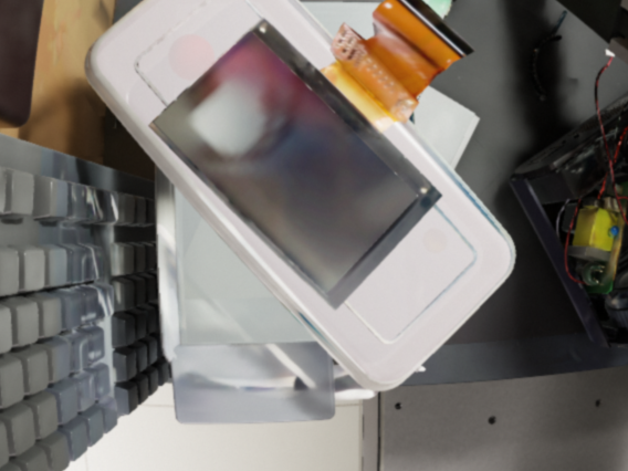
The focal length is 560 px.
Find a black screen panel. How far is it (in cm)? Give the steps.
Pixel: (310, 167)
Edges: (240, 219), (442, 17)
Size in the image = sqrt((442 - 240)^2 + (219 - 17)^2) = 286 px
Physical size: about 10.1 cm
Distance = focal length * physical size / size in the image = 560 * 10.1 / 286 = 19.8 cm
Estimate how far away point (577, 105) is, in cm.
44.2
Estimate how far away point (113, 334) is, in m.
0.267
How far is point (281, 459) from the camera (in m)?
1.077
